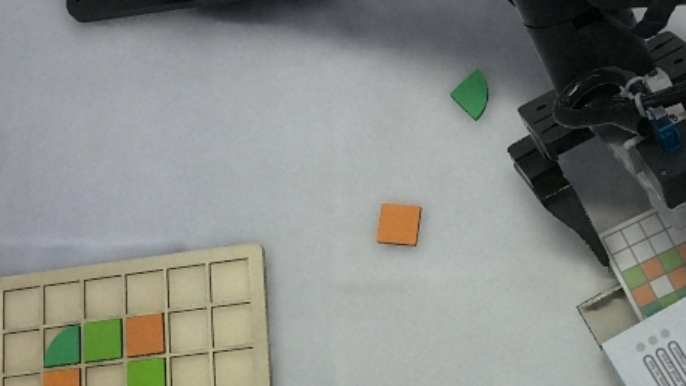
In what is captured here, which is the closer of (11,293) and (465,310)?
(465,310)

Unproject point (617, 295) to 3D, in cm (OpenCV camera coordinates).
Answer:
(16.6, 6.2, 82.7)

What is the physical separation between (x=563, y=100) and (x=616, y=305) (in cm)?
15.7

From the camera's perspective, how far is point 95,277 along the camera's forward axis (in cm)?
90.5

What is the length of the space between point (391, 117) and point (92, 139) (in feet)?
0.696

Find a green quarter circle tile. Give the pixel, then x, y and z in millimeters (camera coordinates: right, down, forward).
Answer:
(468, 95), at (81, -64, 882)

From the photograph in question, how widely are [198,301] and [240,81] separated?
155mm

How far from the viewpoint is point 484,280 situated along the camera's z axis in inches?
33.48

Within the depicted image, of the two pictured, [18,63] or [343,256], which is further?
[18,63]

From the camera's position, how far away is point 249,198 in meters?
0.903

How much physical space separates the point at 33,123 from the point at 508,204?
34.2 cm

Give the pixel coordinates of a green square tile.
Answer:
(144, 373)

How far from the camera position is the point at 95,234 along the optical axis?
36.33 inches

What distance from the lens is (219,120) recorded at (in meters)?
0.924

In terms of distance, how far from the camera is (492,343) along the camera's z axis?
2.751 ft

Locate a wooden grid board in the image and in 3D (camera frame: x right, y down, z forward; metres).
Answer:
[237, 331], at (-0.068, 0.089, 0.874)

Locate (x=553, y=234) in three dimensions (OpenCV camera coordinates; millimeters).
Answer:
(131, 26, 848)

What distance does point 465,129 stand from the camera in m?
0.881

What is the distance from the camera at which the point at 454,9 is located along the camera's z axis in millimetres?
906

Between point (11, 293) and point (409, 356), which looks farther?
point (11, 293)
